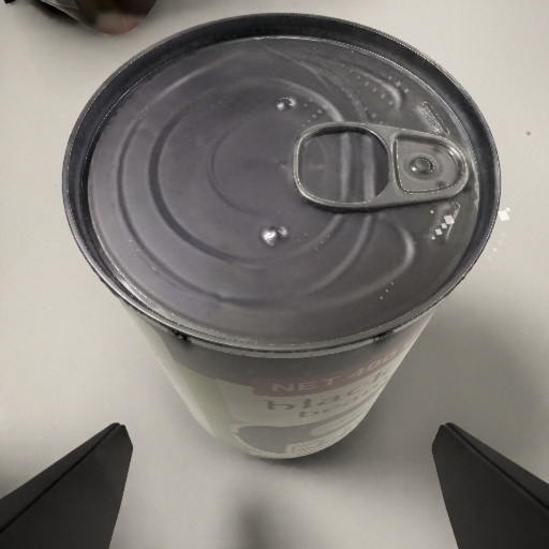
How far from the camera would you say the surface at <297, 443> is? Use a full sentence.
Relative to the camera, the surface at <297, 443> sits at a depth of 13.7 centimeters.
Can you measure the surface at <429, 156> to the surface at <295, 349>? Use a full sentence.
A string stretched from the surface at <429, 156> to the surface at <295, 349> would measure 4.6 centimeters.
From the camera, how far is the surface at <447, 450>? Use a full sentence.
From the look of it, the surface at <447, 450> is 11.2 centimeters from the camera.
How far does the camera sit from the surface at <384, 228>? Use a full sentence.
The z-distance from the camera to the surface at <384, 228> is 8.4 centimeters.
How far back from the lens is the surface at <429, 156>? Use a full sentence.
The surface at <429, 156> has a depth from the camera of 9.1 centimeters.
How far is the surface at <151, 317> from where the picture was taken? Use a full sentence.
The distance between the lens and the surface at <151, 317> is 7.2 centimeters.
